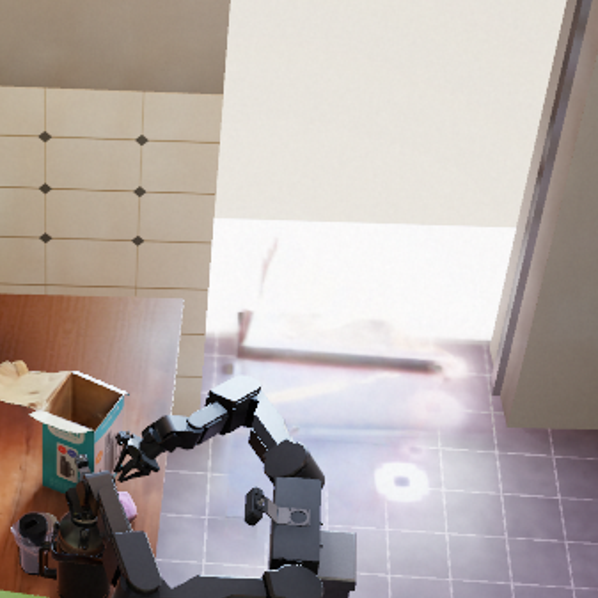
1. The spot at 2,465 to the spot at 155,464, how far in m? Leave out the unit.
0.54
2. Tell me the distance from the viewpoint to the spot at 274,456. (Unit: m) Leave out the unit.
4.25
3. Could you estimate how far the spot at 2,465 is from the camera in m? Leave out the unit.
4.62
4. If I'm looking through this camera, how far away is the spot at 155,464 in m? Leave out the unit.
4.31
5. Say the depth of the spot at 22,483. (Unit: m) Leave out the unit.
4.58
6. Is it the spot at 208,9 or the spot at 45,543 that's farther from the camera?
spot at 208,9
